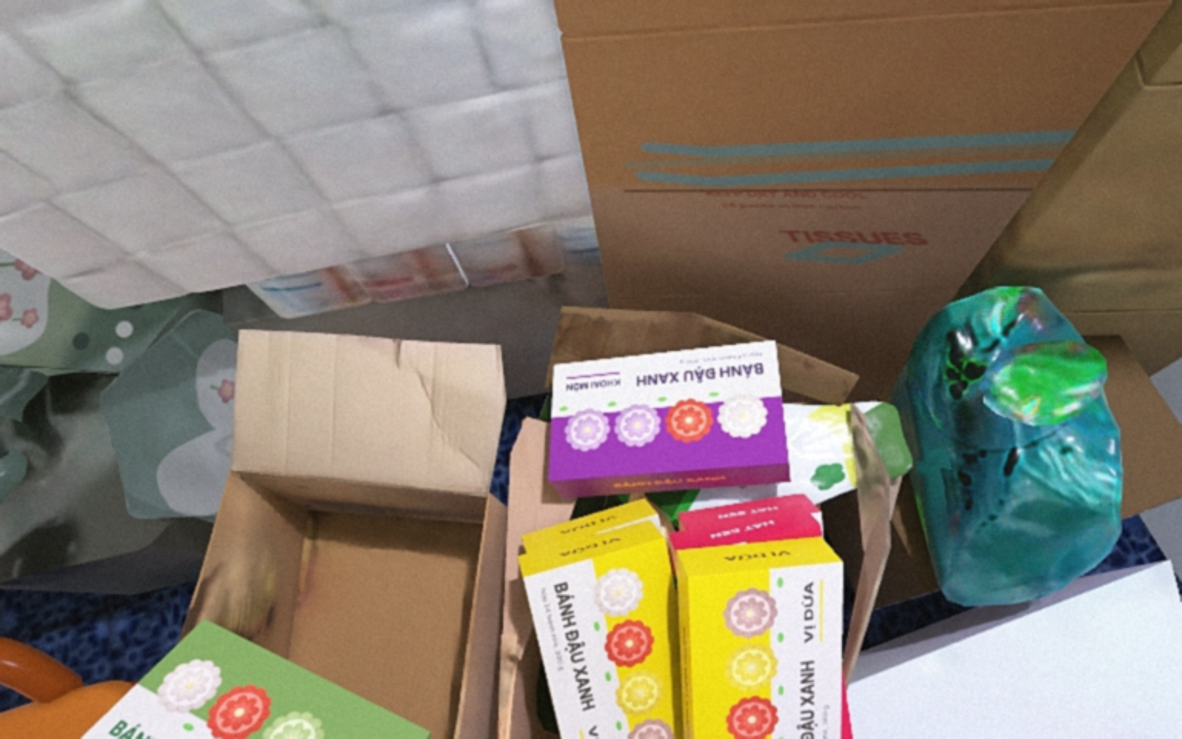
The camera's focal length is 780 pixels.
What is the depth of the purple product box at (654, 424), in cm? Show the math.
Real size ≈ 23.3 cm
Endpoints: (551, 436), (783, 410)
Size in pixels = sqrt((783 - 551)^2 + (436 - 410)^2) = 233 px
Depth = focal length * real size / size in pixels = 780 * 23.3 / 233 = 78.0 cm
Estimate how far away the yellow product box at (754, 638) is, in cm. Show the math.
Real size ≈ 13.9 cm
Endpoints: (680, 638), (841, 638)
Size in pixels = 841 - 680 = 161 px
Depth = focal length * real size / size in pixels = 780 * 13.9 / 161 = 67.3 cm
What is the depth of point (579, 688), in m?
0.721
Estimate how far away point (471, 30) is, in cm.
55.8
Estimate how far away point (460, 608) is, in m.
0.971
